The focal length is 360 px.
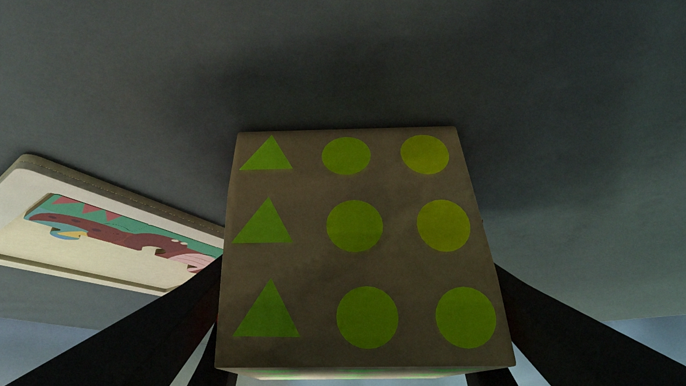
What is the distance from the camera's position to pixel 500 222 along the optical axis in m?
0.147

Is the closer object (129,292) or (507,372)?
(507,372)

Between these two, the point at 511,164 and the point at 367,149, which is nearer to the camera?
the point at 367,149

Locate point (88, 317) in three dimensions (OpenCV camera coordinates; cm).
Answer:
(-22.1, 10.8, 31.5)

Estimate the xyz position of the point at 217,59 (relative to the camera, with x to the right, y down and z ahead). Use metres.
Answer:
(-0.026, -0.028, 0.075)

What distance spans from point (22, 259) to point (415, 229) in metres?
0.191

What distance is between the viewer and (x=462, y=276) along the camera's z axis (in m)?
0.075

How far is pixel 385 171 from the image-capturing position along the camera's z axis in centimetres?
8.6

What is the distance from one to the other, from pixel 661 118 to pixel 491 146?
4.1 centimetres

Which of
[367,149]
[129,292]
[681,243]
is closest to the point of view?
[367,149]

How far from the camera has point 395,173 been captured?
86mm

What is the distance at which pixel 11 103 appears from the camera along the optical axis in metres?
0.086

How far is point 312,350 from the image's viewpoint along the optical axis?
68 mm

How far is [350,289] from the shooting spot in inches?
2.87

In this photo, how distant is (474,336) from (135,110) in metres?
0.091

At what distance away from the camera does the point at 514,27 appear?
2.71 inches

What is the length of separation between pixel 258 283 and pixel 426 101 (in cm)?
5.6
